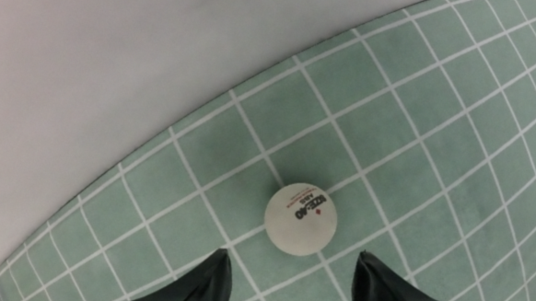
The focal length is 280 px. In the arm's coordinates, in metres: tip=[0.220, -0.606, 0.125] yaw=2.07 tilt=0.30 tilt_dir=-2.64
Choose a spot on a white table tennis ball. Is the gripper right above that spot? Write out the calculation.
White table tennis ball: at (308, 223)
Going straight down, the gripper lands at: (295, 252)
Offset right in the picture ≈ 0.006 m
Offset up in the picture ≈ 0.016 m
Picture right, in the arm's axes = (cos(yaw), sin(yaw)) = (cos(2.07), sin(2.07)) = (-0.479, 0.878)
Picture up, in the arm's axes = (-sin(yaw), cos(yaw)) = (-0.878, -0.479)
Move = offset right × picture right + offset up × picture up = 0.006 × (-0.479, 0.878) + 0.016 × (-0.878, -0.479) = (-0.017, -0.002) m
Target = tip + move = (0.220, -0.606) + (-0.017, -0.002) = (0.203, -0.608) m
Distance to move = √((-0.017)² + (-0.002)²) = 0.017 m
Lined up (within 0.02 m)? 0.017 < 0.02, so yes
